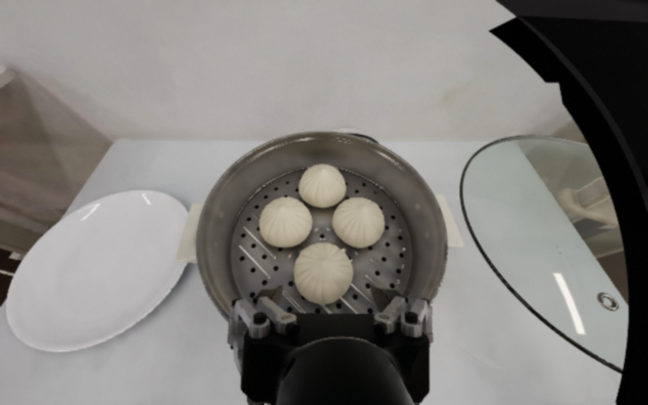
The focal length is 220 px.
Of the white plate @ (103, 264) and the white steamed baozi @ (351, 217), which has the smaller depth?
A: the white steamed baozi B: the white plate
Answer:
A
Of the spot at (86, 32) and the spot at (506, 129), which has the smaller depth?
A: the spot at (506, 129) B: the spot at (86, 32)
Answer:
B
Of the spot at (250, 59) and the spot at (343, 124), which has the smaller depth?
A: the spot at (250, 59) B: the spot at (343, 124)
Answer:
A
